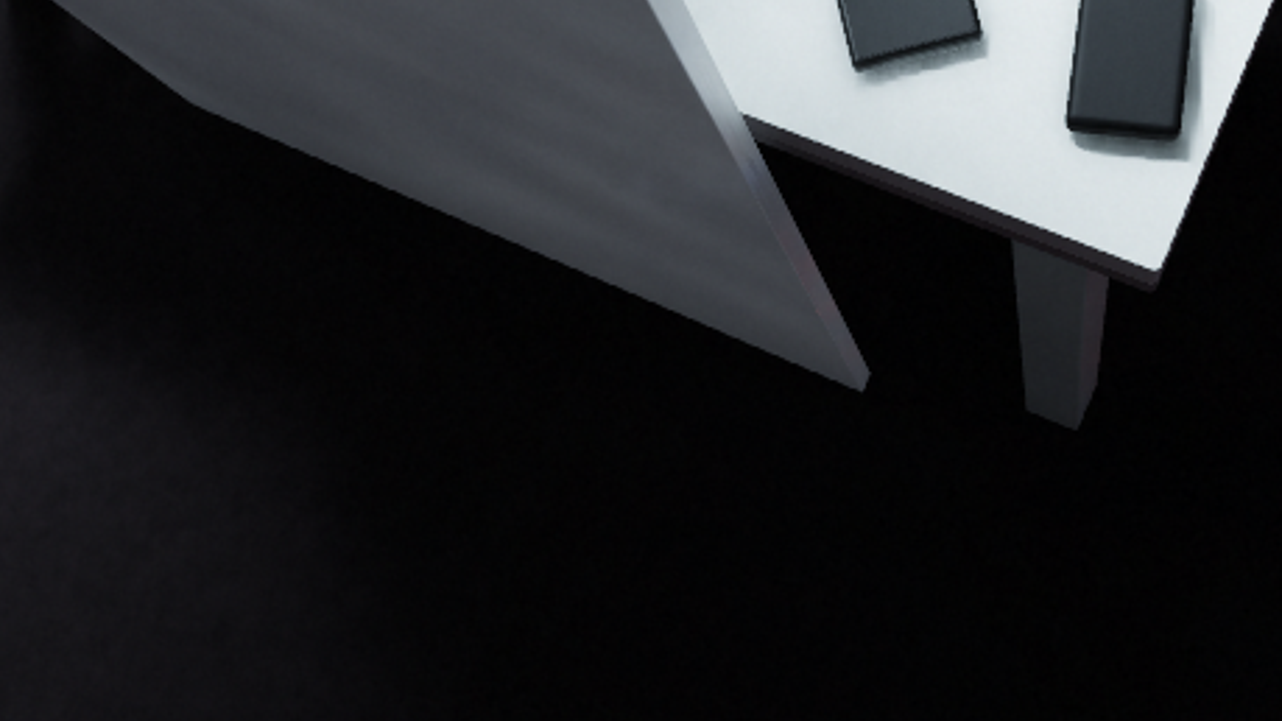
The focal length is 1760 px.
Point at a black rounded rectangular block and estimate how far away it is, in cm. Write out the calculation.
Pixel: (1138, 32)
Edge pixels: (1072, 45), (1189, 57)
Size in the image = √((1189 − 1072)² + (57 − 45)²) = 118 px
Real size ≈ 5.9 cm
Distance = focal length × real size ÷ size in the image = 1760 × 5.9 ÷ 118 = 88.0 cm
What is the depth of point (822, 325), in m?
1.417
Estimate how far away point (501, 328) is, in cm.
178.3
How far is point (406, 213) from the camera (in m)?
1.845
